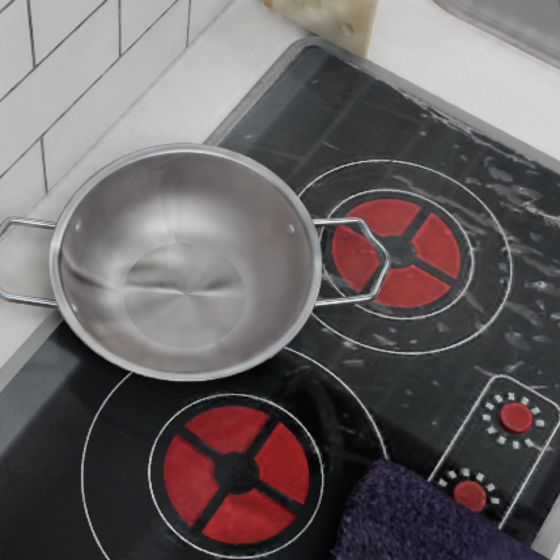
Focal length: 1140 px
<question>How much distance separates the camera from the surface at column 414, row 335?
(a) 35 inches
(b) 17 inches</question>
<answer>b</answer>
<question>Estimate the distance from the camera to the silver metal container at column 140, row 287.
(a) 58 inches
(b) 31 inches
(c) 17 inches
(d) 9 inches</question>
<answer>c</answer>
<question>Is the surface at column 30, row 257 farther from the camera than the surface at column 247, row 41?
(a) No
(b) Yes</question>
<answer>a</answer>
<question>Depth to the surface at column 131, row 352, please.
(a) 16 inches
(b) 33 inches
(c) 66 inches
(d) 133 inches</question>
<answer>a</answer>
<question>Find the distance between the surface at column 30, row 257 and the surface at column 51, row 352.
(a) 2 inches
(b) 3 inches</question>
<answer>a</answer>
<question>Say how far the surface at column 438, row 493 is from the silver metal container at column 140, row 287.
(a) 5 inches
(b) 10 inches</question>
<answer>a</answer>
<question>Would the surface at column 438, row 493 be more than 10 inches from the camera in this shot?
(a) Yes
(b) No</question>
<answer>a</answer>
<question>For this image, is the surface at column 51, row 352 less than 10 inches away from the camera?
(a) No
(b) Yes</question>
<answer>a</answer>
